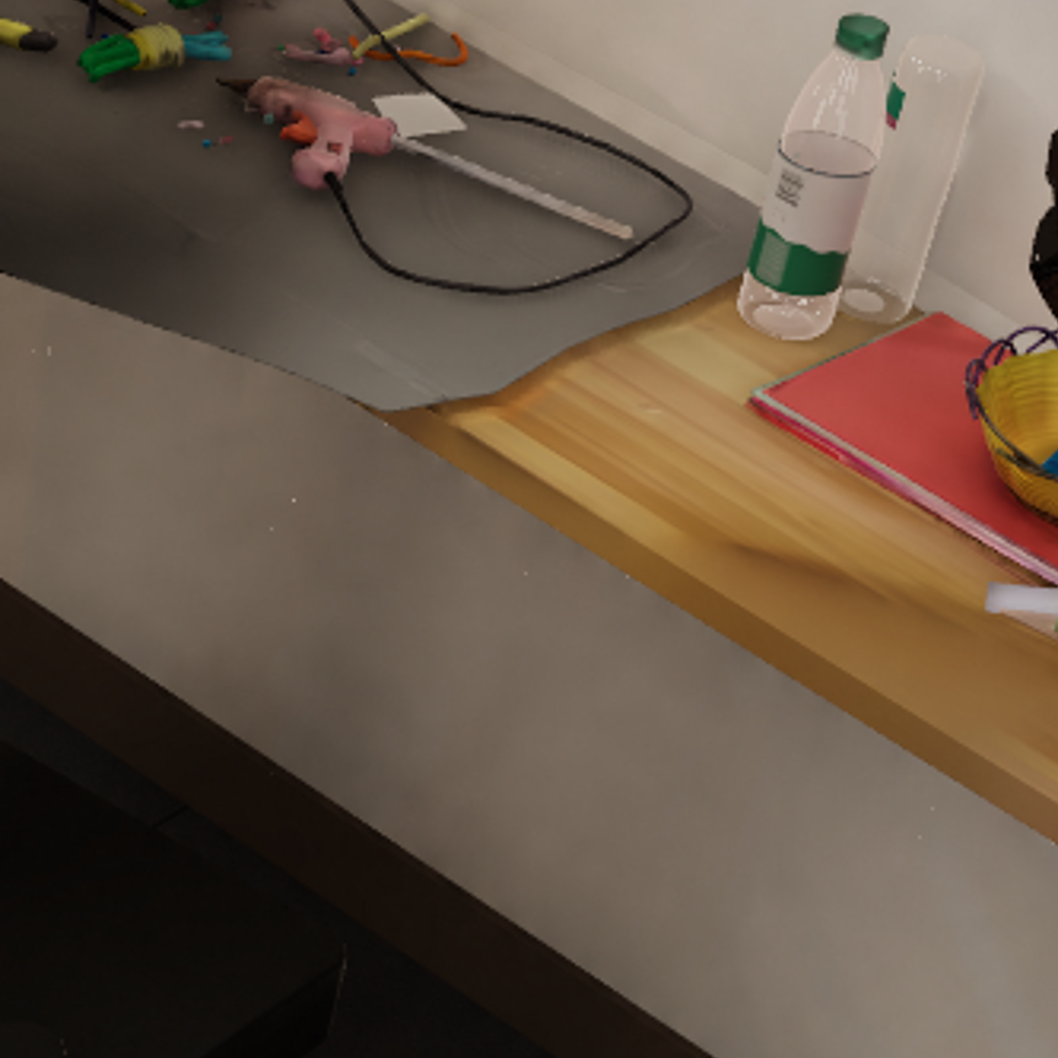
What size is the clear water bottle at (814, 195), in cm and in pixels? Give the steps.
Actual size ≈ 20.0 cm
Endpoints: (775, 336), (853, 60)
Size in the image = √((853 − 775)² + (336 − 60)²) = 287 px
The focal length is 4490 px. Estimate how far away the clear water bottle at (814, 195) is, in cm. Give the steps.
Distance = focal length × actual size / size in the image = 4490 × 20.0 / 287 = 312.9 cm
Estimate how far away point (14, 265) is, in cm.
278.0
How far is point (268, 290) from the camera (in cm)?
283.2
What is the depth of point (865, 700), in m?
2.650
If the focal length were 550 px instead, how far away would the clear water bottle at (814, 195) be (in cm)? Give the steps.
Distance = focal length × actual size / size in the image = 550 × 20.0 / 287 = 38.3 cm
